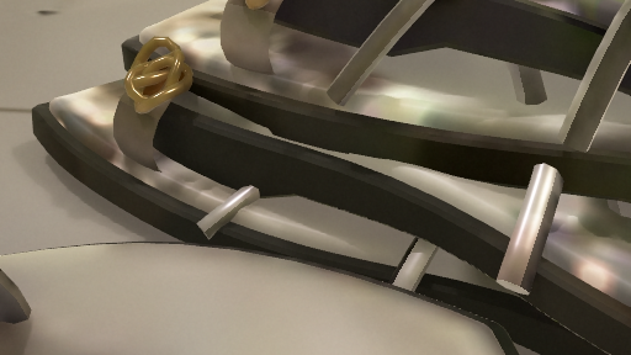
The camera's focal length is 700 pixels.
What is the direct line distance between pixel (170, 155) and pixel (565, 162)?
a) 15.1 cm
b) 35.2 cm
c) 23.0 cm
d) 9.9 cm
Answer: d
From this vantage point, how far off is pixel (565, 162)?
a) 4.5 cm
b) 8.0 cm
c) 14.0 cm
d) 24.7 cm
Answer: c
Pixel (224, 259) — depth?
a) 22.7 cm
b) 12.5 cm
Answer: b
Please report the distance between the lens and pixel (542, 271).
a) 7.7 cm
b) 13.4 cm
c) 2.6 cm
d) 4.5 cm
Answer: b
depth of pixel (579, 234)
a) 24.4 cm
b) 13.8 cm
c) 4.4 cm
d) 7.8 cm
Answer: b
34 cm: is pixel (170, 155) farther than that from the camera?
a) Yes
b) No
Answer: b
